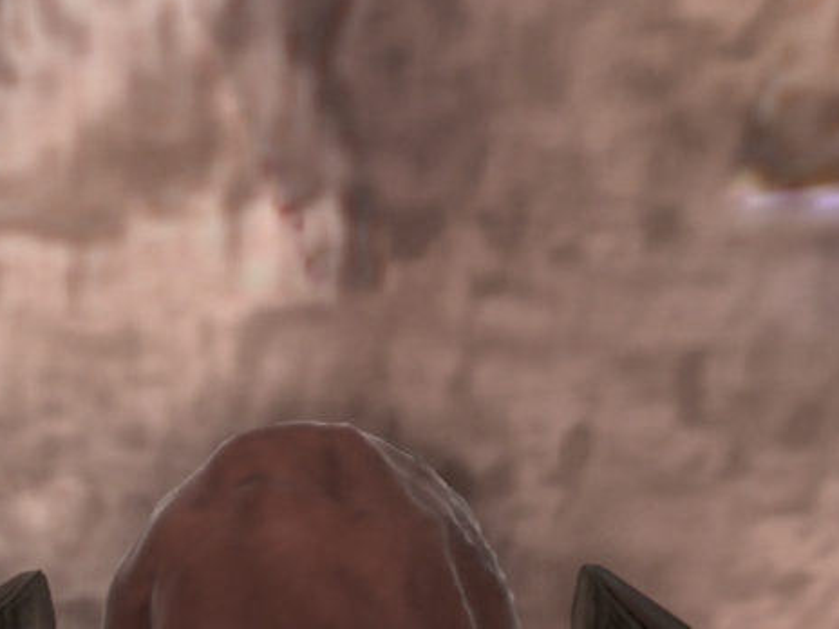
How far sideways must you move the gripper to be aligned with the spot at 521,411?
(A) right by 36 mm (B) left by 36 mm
(A)
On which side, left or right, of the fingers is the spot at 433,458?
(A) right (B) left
(A)
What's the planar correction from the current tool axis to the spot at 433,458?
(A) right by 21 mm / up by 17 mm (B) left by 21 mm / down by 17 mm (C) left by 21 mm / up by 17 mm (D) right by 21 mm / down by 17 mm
(A)
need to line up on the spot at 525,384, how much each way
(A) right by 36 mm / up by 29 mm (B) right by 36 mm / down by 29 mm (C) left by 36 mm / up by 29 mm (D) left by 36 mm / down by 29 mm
(A)
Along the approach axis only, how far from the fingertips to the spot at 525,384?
17 mm
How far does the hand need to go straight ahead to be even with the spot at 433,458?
15 mm
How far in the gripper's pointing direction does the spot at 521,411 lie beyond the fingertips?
16 mm
